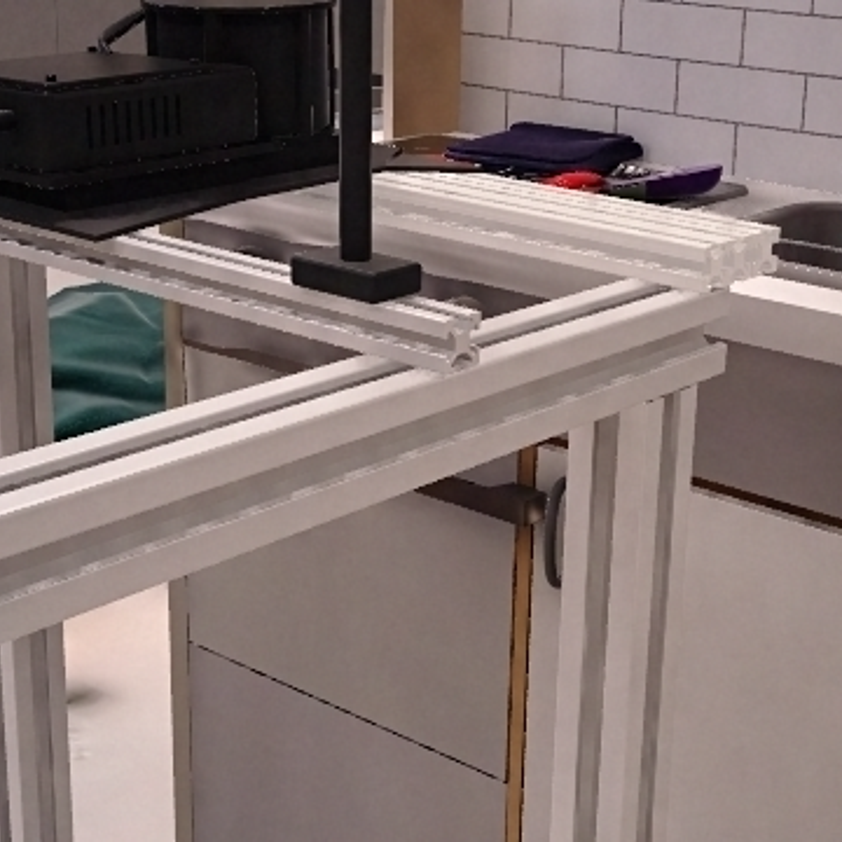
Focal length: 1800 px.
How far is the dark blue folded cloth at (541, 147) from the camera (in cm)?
123.8
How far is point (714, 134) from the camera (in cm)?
120.7
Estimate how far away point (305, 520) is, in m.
0.60
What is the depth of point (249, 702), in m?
1.24
